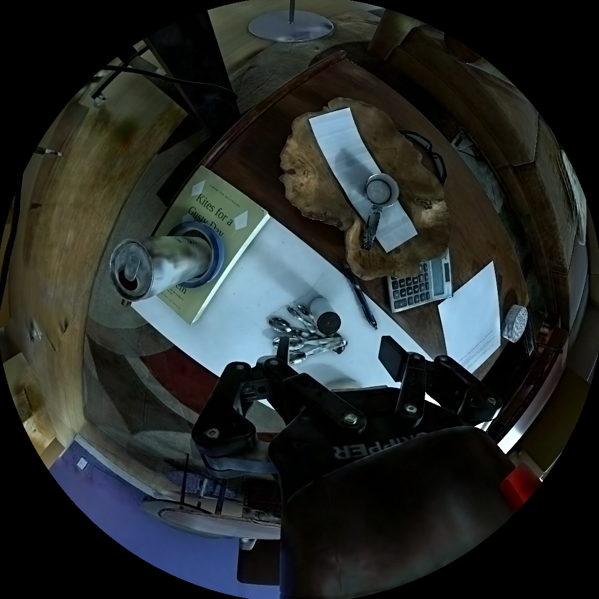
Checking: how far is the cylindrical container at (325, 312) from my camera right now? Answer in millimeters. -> 265 millimeters
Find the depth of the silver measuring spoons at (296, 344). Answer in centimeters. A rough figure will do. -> 35 centimeters
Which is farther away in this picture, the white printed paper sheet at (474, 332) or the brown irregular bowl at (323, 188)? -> the white printed paper sheet
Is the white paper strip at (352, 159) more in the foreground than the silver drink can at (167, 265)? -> no
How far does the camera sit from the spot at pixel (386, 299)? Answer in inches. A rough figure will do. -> 14 inches
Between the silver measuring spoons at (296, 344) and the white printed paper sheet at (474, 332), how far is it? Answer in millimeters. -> 437 millimeters
